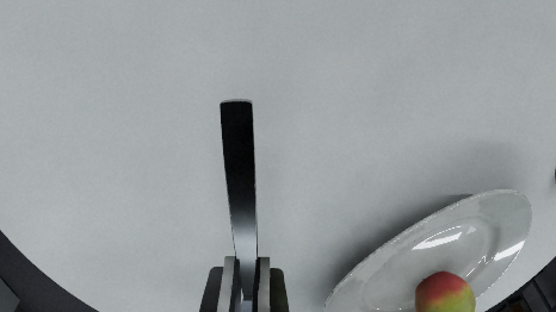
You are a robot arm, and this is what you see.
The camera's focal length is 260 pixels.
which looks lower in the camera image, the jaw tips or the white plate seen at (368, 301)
the white plate seen at (368, 301)

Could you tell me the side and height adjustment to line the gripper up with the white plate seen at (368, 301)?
right by 123 millimetres, down by 146 millimetres

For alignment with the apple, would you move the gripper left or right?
right

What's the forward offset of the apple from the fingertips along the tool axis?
14 millimetres

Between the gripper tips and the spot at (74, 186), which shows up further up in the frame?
the spot at (74, 186)

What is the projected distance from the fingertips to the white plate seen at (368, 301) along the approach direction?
61 millimetres

